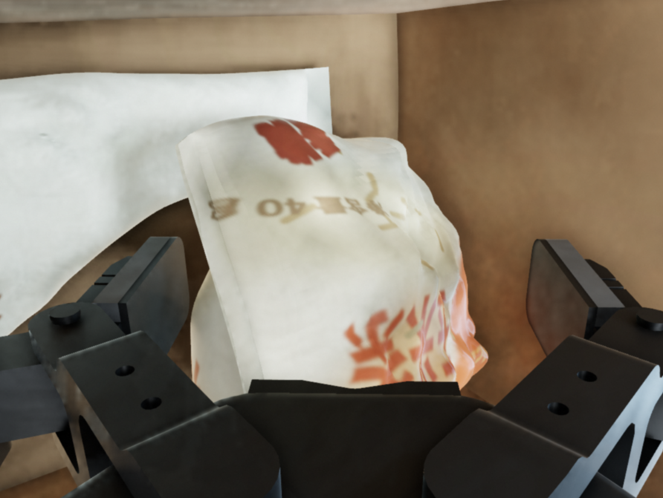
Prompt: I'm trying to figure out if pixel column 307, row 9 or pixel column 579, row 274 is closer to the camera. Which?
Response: pixel column 579, row 274

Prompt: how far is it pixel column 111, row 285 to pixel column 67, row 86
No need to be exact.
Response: 0.05 meters

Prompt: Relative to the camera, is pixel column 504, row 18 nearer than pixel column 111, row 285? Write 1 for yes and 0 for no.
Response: 0

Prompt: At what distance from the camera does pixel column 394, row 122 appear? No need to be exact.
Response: 0.21 meters

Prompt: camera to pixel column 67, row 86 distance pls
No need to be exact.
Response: 0.13 meters

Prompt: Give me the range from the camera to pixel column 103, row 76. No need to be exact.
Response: 0.14 meters

